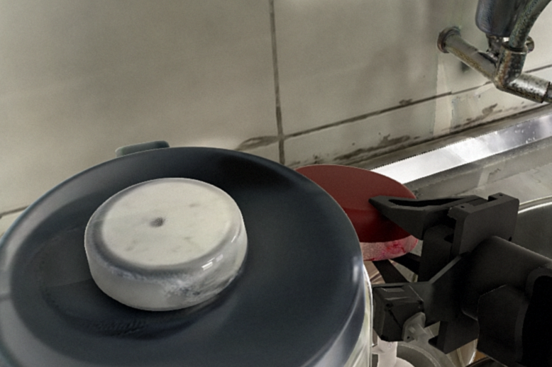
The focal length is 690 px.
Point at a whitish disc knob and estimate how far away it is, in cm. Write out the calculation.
Pixel: (183, 263)
Edges: (88, 263), (244, 224)
Apparent size = √((244 - 88)² + (263 - 224)²) = 161 px
Physical size ≈ 5.2 cm
Depth = focal length · physical size / apparent size = 690 · 5.2 / 161 = 22.3 cm
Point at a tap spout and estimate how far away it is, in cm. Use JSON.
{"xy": [533, 9], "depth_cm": 71.8}
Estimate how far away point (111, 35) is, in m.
0.70
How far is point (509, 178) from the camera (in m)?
0.90
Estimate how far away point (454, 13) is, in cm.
84.8
